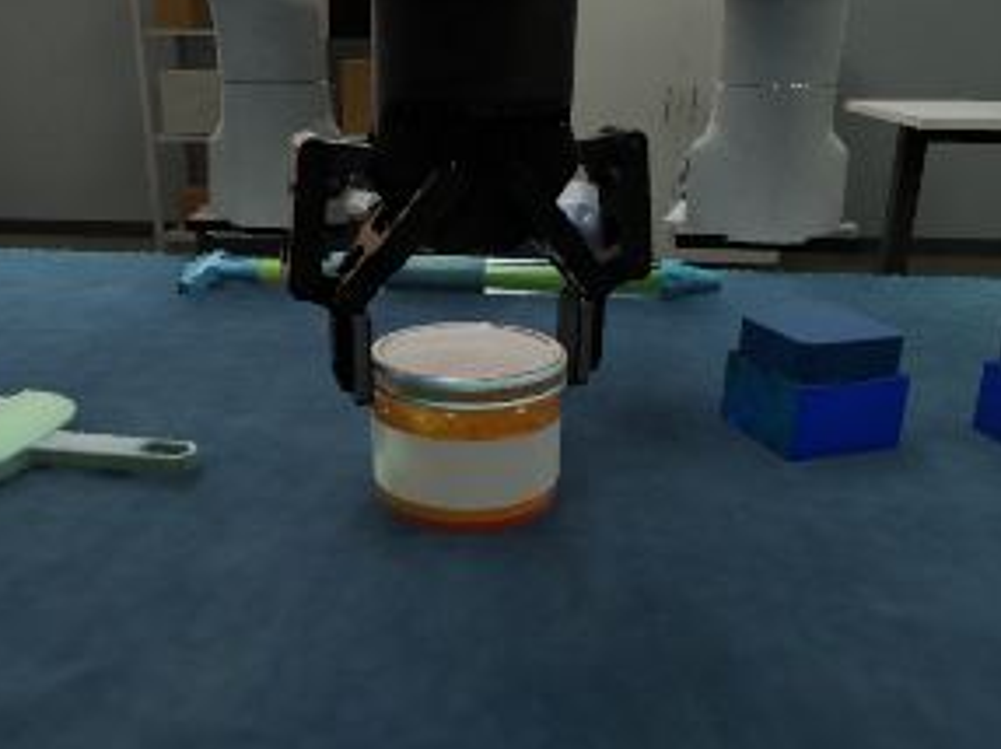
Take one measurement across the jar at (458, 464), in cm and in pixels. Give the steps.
Real span ≈ 7.6 cm
Edges: (374, 466), (559, 463)
Span in pixels = √((559 - 374)² + (466 - 463)²) = 185 px
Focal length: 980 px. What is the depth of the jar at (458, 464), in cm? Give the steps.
Distance from the camera = focal length · real span / span in pixels = 980 · 7.6 / 185 = 40.3 cm
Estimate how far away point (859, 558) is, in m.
0.381
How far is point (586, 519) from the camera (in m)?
0.411
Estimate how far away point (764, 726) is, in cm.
28.8
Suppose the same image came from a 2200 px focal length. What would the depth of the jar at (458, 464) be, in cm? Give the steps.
Distance from the camera = focal length · real span / span in pixels = 2200 · 7.6 / 185 = 90.4 cm
